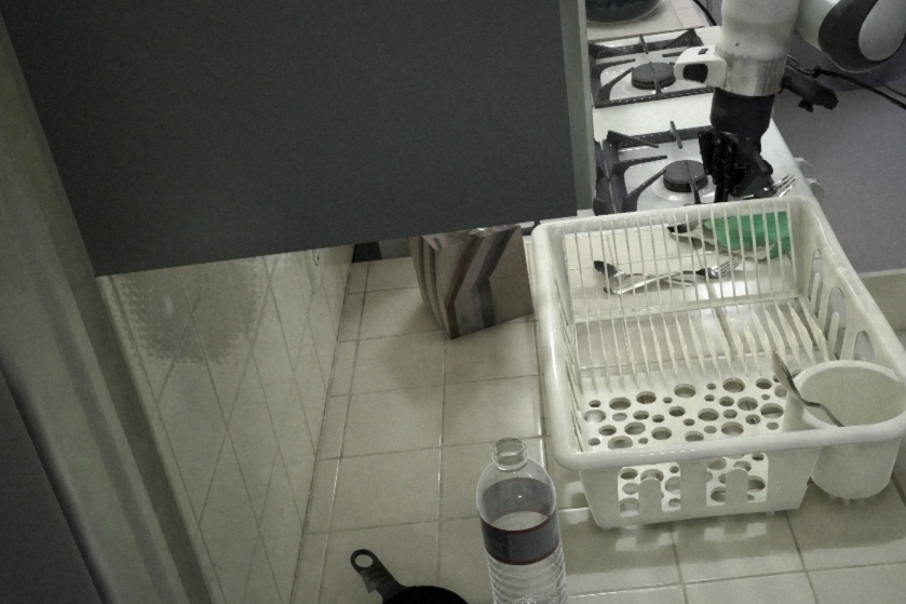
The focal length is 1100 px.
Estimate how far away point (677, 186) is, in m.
1.653
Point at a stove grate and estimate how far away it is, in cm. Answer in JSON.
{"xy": [687, 134], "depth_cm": 176.8}
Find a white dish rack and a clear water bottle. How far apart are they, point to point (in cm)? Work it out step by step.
White dish rack: at (785, 467), depth: about 99.5 cm
Clear water bottle: at (503, 514), depth: about 87.0 cm
Gap in the image plane: about 25.5 cm
Depth gap = 99.5 - 87.0 = 12.5 cm
Total distance = sqrt(gap in the image plane^2 + depth gap^2) = sqrt(25.5^2 + 12.5^2) = 28.4 cm
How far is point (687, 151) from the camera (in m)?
1.767
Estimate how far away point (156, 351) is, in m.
0.739
